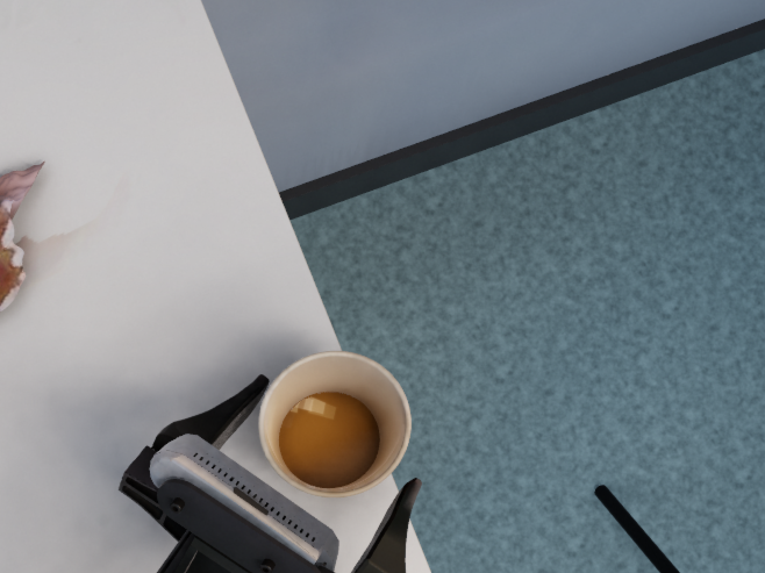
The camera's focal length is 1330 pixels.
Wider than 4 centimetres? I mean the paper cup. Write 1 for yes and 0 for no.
1

